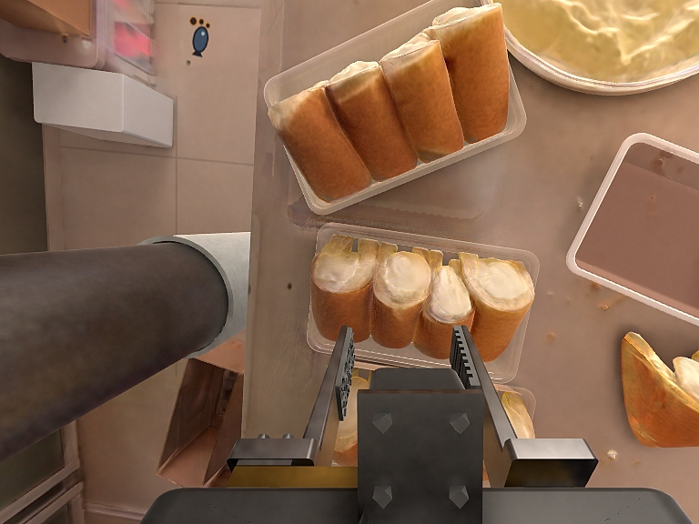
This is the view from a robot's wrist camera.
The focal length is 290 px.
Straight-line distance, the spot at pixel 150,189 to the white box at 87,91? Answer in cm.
~37.9 cm.
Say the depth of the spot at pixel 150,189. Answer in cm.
~142.3 cm.
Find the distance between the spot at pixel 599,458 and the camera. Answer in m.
~0.269 m.
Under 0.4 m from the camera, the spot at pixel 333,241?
Yep.
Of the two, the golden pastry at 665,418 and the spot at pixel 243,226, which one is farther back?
The spot at pixel 243,226.
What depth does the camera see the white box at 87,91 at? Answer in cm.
~117.8 cm.
